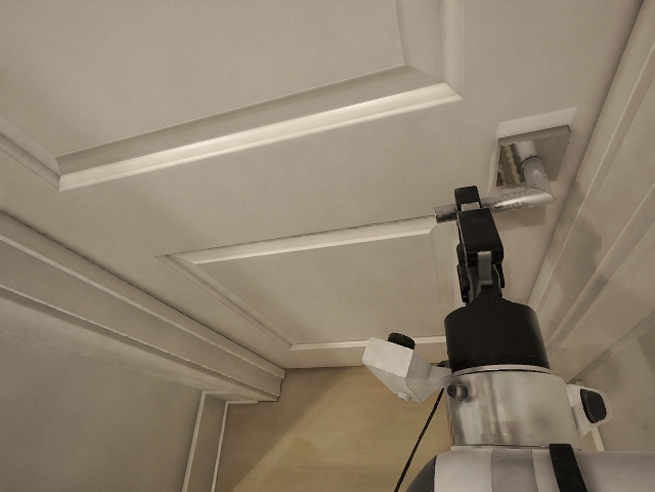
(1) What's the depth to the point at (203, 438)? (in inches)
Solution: 46.7 in.
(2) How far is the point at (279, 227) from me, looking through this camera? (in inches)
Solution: 20.7 in.
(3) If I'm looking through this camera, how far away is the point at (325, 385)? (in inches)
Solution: 49.3 in.
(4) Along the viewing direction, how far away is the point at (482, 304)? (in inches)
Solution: 11.4 in.
